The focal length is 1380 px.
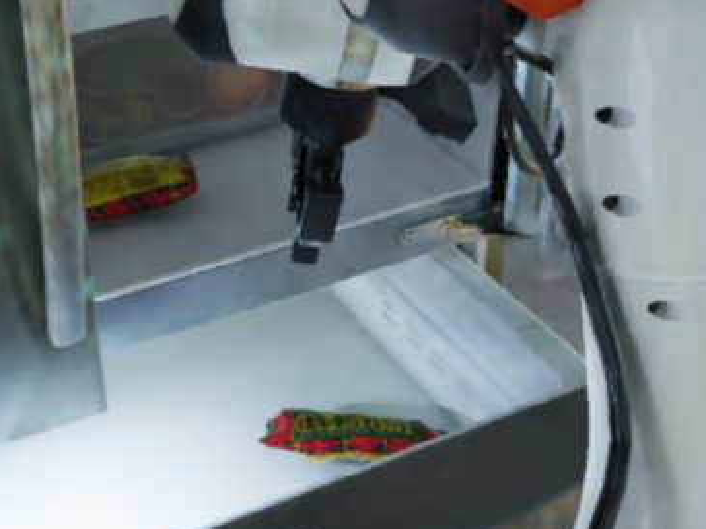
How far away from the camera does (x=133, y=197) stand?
1.239 metres

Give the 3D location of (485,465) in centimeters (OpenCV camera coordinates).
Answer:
(10.0, 15.3, 104.3)

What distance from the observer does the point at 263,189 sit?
1.298m

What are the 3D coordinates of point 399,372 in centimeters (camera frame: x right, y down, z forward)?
(4.7, 10.9, 138.9)

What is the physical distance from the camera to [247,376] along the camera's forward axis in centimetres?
137.8

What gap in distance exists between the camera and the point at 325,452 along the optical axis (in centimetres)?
123.3

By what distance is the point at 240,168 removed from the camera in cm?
133.0

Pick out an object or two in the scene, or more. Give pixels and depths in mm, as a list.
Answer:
- burrito packet [314,424]: 1242 mm

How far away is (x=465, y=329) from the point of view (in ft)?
4.254

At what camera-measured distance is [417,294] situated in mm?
1351

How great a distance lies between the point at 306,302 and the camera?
1487mm

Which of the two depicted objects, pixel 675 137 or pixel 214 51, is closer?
pixel 675 137

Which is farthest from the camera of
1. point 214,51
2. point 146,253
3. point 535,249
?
point 535,249

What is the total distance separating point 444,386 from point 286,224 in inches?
8.77

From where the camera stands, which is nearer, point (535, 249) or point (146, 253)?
point (146, 253)

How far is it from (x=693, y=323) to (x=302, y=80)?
618 mm

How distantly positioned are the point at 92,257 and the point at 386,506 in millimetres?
363

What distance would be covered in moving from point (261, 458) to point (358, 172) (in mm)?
287
